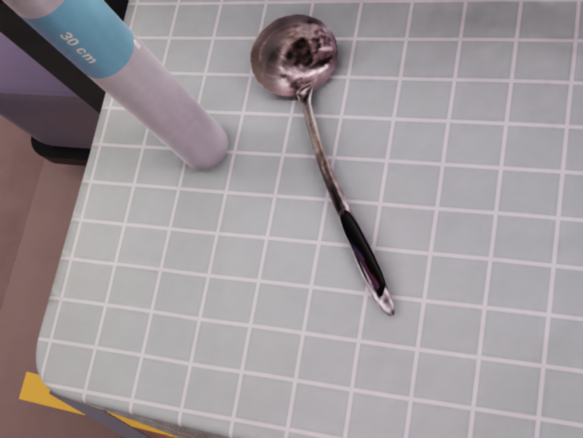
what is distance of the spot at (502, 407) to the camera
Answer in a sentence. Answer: The spot at (502, 407) has a depth from the camera of 60.8 cm.
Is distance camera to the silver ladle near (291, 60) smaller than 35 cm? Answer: No
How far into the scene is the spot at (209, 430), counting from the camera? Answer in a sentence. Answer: The spot at (209, 430) appears at a camera distance of 67.3 cm.
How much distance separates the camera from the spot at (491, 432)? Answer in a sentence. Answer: The range from the camera to the spot at (491, 432) is 60.5 cm.
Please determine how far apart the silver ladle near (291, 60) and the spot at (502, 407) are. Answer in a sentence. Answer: The Euclidean distance from the silver ladle near (291, 60) to the spot at (502, 407) measures 35.1 cm.
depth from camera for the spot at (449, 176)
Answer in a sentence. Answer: The spot at (449, 176) sits 67.6 cm from the camera.
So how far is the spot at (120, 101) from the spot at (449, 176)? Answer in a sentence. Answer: The straight-line distance between the spot at (120, 101) and the spot at (449, 176) is 27.1 cm.
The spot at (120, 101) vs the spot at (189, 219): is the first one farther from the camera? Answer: No
